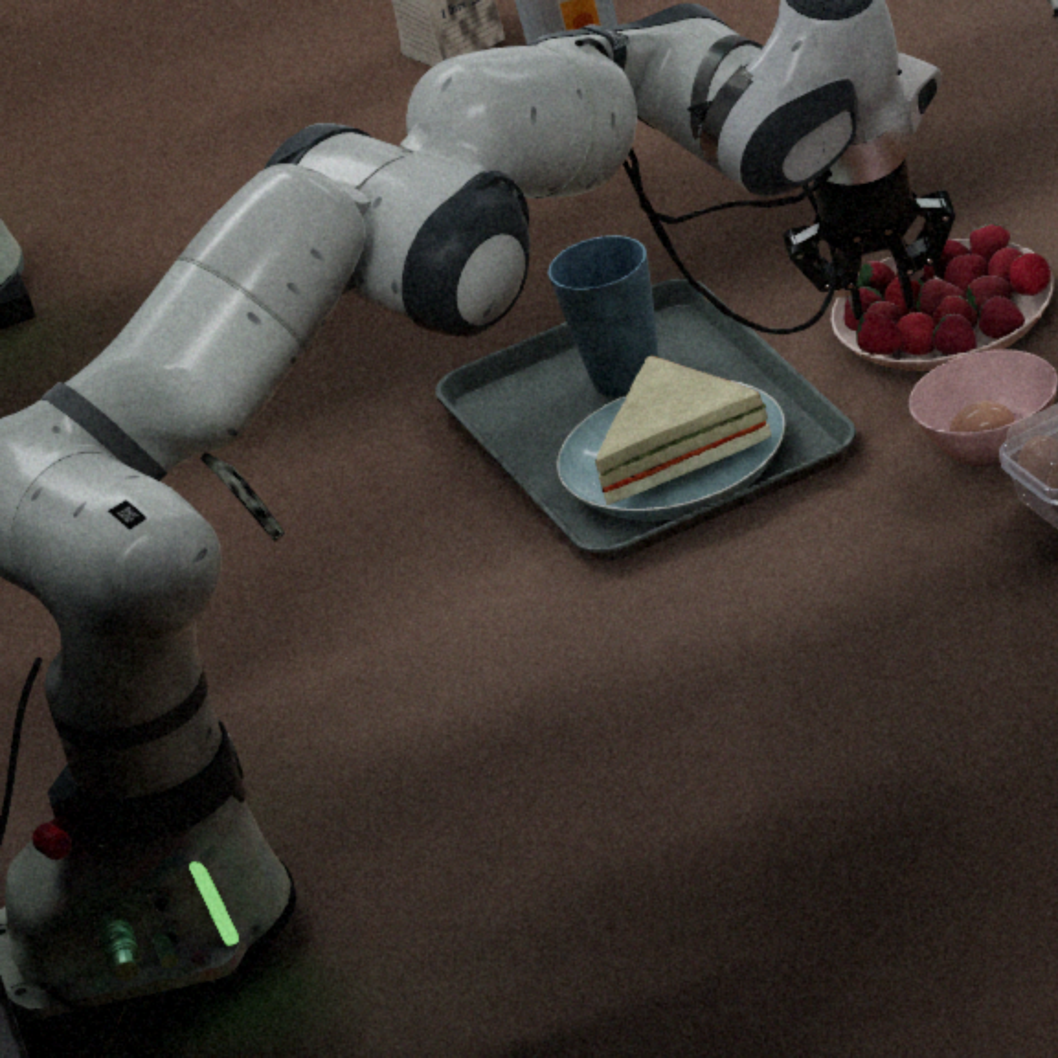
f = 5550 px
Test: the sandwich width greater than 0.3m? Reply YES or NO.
NO
